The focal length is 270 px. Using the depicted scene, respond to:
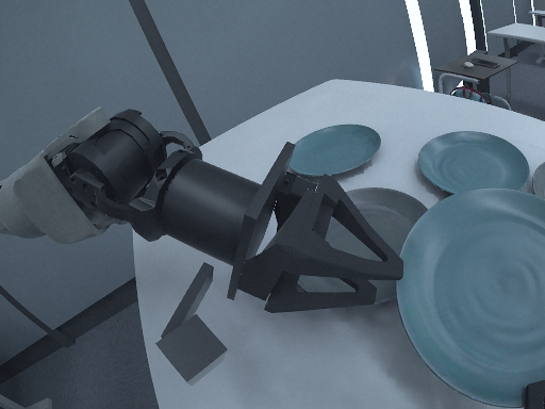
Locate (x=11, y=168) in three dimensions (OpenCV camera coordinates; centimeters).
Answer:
(-118.8, -16.2, 83.6)

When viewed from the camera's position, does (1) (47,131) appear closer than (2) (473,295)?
No

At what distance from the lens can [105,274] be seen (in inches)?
50.00

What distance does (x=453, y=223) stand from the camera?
196 millimetres

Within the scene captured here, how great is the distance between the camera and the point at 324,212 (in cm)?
16.0

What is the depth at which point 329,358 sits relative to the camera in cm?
22.9

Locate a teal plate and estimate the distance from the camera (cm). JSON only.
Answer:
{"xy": [320, 147], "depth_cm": 53.7}

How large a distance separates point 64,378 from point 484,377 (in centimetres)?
201.8

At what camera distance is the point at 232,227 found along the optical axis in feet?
0.50

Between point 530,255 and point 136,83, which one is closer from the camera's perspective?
point 530,255

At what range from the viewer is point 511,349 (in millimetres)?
108

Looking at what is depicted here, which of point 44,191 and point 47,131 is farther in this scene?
point 47,131

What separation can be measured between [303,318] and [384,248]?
150mm

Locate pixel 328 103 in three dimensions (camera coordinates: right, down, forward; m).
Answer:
(0.159, -0.286, 0.734)

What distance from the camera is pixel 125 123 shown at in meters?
0.18

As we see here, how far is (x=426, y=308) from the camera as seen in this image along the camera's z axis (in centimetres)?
15.6

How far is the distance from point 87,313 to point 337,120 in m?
1.75

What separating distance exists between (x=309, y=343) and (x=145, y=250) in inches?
14.48
